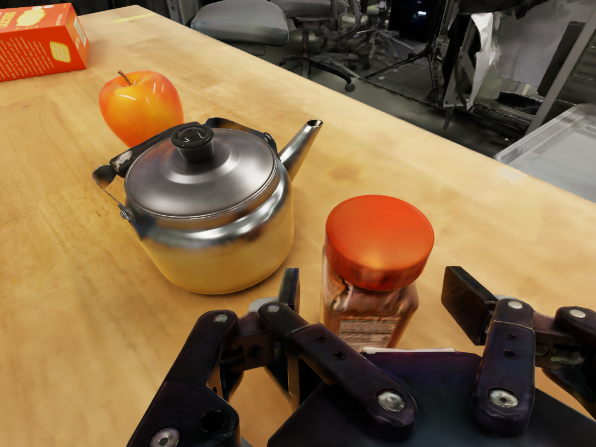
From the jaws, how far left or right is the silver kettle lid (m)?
left: 0.10

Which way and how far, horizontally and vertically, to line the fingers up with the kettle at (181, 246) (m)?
left: 0.11, then up: 0.01

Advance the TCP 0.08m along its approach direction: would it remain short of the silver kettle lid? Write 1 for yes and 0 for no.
0

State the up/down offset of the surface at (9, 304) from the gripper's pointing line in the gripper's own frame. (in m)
down: 0.04

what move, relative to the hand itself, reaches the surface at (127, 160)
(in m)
left: 0.17, then up: 0.05, then forward: 0.09

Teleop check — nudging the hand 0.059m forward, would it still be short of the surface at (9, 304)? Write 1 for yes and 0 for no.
0

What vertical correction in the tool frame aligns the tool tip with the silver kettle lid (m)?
up: 0.05

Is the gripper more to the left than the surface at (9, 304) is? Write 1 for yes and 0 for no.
0

